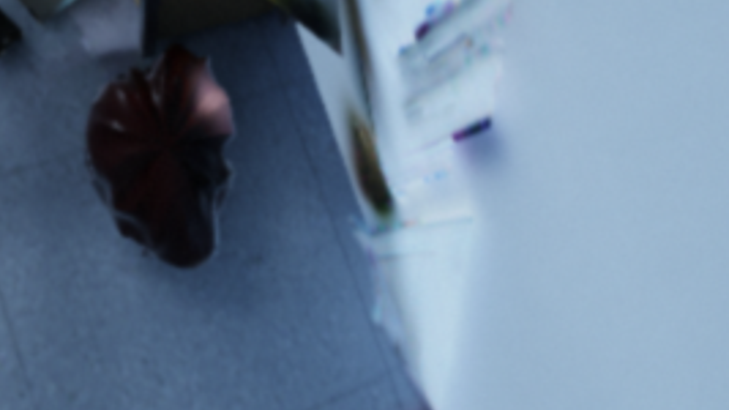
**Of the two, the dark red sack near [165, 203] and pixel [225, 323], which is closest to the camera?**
That's the dark red sack near [165, 203].

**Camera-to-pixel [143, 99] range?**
Looks like 1.20 m.

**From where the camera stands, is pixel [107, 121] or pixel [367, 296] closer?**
Pixel [107, 121] is closest.

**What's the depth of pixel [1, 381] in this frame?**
Looks like 1.33 m.

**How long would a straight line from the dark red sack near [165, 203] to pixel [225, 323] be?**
Straight line: 0.34 m.

